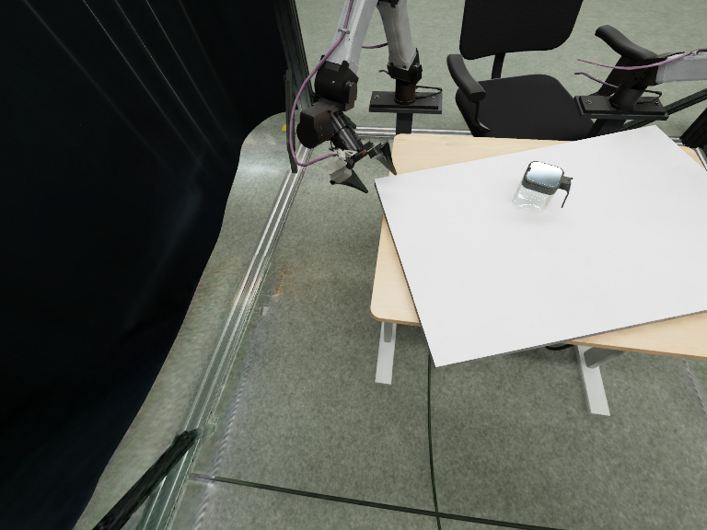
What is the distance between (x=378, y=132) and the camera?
197.7 centimetres

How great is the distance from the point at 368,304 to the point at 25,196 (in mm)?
1138

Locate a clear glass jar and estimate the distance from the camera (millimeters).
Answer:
[537,189], 724 millimeters

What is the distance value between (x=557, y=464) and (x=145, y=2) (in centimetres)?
227.6

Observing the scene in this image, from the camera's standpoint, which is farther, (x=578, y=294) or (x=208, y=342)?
(x=208, y=342)

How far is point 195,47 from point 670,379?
2.447 m

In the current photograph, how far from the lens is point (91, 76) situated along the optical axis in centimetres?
107.5

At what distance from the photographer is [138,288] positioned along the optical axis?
123.0cm

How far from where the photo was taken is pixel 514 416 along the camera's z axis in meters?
1.152

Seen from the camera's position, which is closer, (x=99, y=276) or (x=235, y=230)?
(x=99, y=276)

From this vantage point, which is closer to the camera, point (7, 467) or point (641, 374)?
point (7, 467)

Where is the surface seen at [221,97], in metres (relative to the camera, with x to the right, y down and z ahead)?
(-0.735, -0.930, 1.833)

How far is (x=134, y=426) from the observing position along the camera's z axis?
121.6 centimetres

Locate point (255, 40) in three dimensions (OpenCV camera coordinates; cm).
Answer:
(-54.5, -124.6, 183.1)

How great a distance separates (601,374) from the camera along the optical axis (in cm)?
120.7

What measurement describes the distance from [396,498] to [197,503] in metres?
0.649

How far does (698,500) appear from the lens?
39.37 inches

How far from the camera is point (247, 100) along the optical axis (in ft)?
6.625
